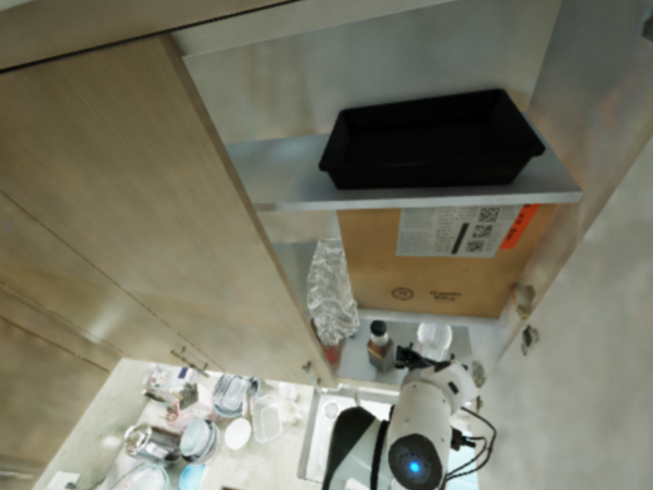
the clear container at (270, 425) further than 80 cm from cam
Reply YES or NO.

YES.

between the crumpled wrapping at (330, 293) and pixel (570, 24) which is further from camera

crumpled wrapping at (330, 293)

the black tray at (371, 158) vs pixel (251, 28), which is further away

black tray at (371, 158)

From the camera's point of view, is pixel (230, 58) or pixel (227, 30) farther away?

pixel (230, 58)

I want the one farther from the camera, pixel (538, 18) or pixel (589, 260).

pixel (538, 18)

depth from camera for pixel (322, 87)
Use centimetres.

50.1

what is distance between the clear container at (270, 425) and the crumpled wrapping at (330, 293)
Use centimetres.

117.8

